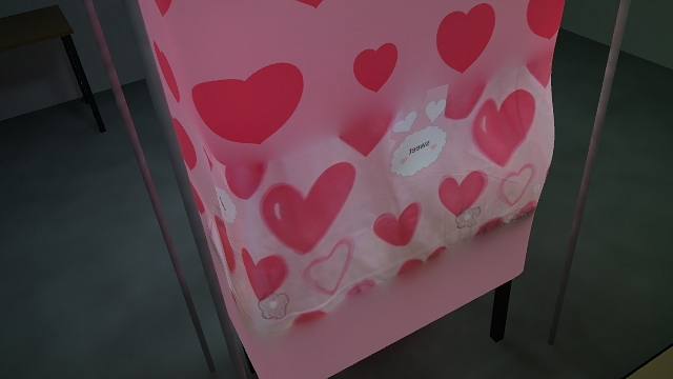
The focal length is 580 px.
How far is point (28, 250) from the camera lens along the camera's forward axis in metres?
3.09

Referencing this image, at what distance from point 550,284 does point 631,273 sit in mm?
374

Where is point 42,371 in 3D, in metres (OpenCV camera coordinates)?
(-1.239, 0.764, 2.443)

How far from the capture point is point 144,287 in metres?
2.79

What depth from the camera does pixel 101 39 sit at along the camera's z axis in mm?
1519

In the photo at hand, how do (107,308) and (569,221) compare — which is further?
(569,221)

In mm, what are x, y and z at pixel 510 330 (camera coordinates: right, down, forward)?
(725, 585, 2417)

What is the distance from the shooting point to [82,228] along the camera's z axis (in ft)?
10.48

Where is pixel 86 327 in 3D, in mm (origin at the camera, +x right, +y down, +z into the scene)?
(-1127, 624, 2615)

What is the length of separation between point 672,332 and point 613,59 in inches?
52.48

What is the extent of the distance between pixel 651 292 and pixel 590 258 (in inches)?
11.43

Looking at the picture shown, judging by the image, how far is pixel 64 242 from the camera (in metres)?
3.11

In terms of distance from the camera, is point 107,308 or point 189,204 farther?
point 107,308

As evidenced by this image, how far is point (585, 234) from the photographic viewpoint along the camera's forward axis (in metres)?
2.84

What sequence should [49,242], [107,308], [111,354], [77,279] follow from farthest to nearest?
[49,242] > [77,279] > [107,308] > [111,354]

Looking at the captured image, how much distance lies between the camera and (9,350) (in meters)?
2.55

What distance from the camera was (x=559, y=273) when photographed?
2648 millimetres

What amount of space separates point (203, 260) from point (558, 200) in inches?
92.41

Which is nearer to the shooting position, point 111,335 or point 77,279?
point 111,335

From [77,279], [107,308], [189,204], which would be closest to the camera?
[189,204]

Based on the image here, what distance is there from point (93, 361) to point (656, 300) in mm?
2416

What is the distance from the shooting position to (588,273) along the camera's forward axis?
263.4cm

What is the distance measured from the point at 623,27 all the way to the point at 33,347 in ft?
8.47
